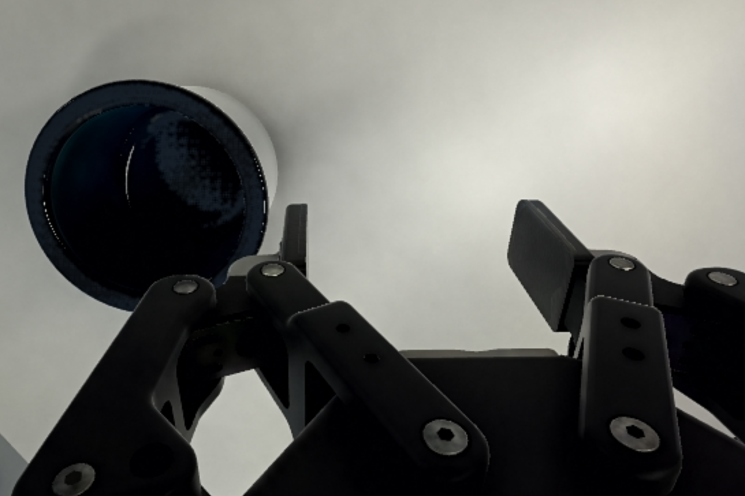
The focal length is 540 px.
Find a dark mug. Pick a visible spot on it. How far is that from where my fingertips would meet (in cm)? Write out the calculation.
Where the fingertips would meet: at (406, 222), depth: about 17.0 cm
Dark mug: at (170, 153), depth: about 30.3 cm
Forward = object depth - fingertip depth = 30.3 - 17.0 = 13.3 cm
Right of the fingertips: about -10.9 cm
Down from the fingertips: about -4.1 cm
Straight-line distance = sqrt(forward^2 + right^2 + down^2) = sqrt(13.3^2 + (-10.9)^2 + (-4.1)^2) = 17.7 cm
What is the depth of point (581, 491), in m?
0.072
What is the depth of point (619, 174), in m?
0.314
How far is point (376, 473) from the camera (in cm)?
7.5
